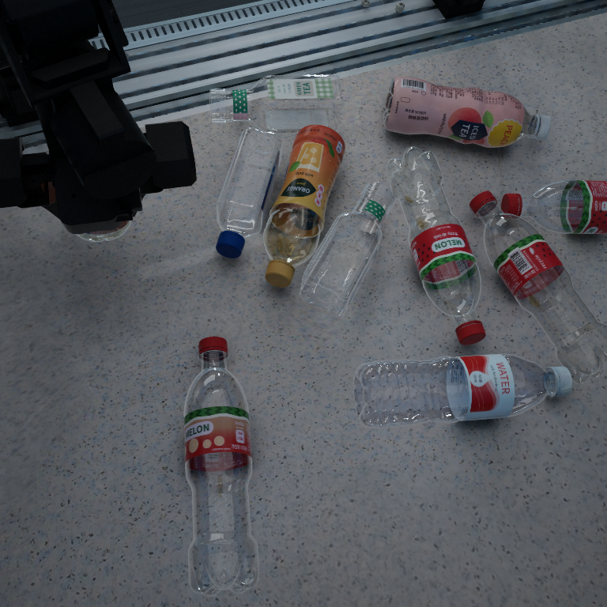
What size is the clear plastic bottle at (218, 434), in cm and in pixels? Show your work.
Physical span ≈ 23.1 cm
Edge pixels: (216, 347), (224, 590)
Span in the image = √((224 − 216)² + (590 − 347)²) = 243 px
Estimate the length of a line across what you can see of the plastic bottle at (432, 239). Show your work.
Physical span ≈ 6.2 cm
Edge pixels: (410, 247), (463, 229)
Span in the image = √((463 − 410)² + (247 − 229)²) = 56 px
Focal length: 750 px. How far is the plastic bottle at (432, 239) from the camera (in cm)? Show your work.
Distance = focal length × physical span / span in the image = 750 × 6.2 / 56 = 83.0 cm
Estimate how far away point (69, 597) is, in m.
0.674
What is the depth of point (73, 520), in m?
0.705
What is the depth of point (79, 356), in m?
0.783
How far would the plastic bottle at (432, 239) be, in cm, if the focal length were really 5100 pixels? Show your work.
Distance = focal length × physical span / span in the image = 5100 × 6.2 / 56 = 564.6 cm
